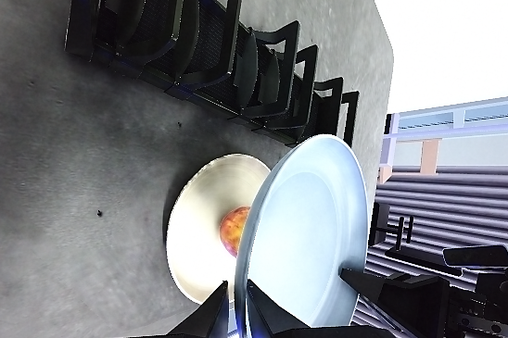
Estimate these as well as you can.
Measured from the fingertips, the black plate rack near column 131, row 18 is 21.9 centimeters away.
